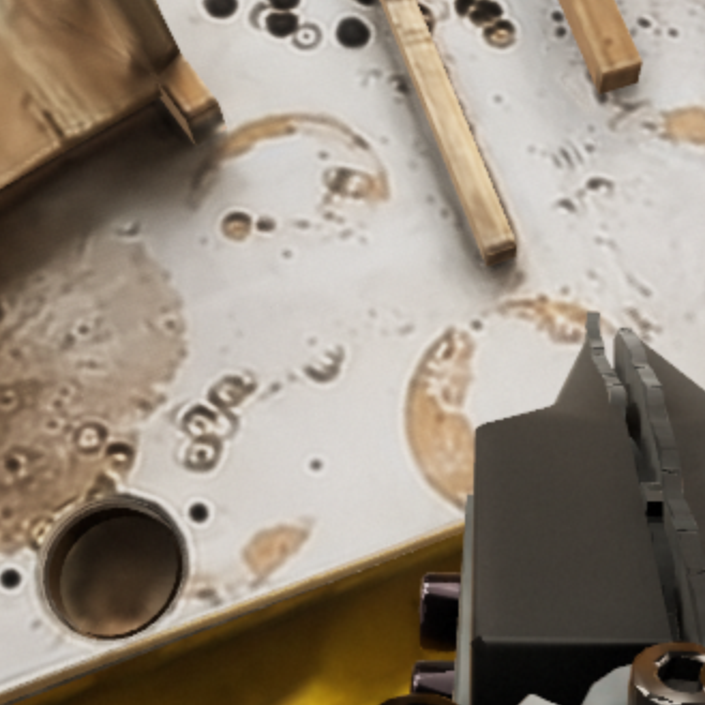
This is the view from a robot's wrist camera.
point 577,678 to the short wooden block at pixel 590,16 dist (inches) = 12.8
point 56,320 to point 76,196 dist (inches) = 1.5
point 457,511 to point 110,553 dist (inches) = 3.7
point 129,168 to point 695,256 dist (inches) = 6.4
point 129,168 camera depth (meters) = 0.376
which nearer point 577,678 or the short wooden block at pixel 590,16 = point 577,678
